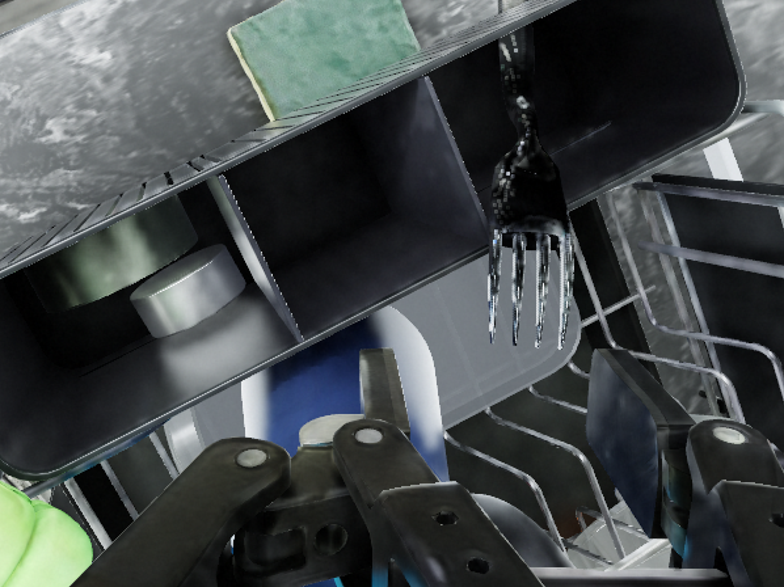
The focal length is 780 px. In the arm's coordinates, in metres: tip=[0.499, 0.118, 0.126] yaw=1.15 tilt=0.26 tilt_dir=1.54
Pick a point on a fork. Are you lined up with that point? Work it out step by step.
Fork: at (521, 222)
Spot straight below the gripper: (375, 303)
Gap right in the picture ≈ 0.037 m
Gap up in the picture ≈ 0.029 m
Picture right, in the arm's axes = (cos(yaw), sin(yaw)) = (cos(1.15), sin(1.15)) = (0.408, 0.913)
Picture up, in the arm's axes = (-sin(yaw), cos(yaw)) = (-0.913, 0.408)
Move = gap right · picture right + gap up · picture up = 0.037 · (0.408, 0.913) + 0.029 · (-0.913, 0.408) = (-0.011, 0.046) m
New position = tip + move = (0.499, 0.118) + (-0.011, 0.046) = (0.488, 0.164) m
Length of the move = √((-0.011)² + 0.046²) = 0.047 m
Lined up (within 0.02 m)? 0.047 ≥ 0.02, so no
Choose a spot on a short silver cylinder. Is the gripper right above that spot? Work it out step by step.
Short silver cylinder: at (178, 302)
Spot straight below the gripper: (375, 303)
Gap right in the picture ≈ -0.061 m
Gap up in the picture ≈ -0.006 m
Picture right, in the arm's axes = (cos(yaw), sin(yaw)) = (cos(1.15), sin(1.15)) = (0.408, 0.913)
Picture up, in the arm's axes = (-sin(yaw), cos(yaw)) = (-0.913, 0.408)
Move = gap right · picture right + gap up · picture up = -0.061 · (0.408, 0.913) + (-0.006) · (-0.913, 0.408) = (-0.019, -0.058) m
New position = tip + move = (0.499, 0.118) + (-0.019, -0.058) = (0.480, 0.060) m
Length of the move = √((-0.019)² + (-0.058)²) = 0.061 m
Lined up (within 0.02 m)? 0.061 ≥ 0.02, so no
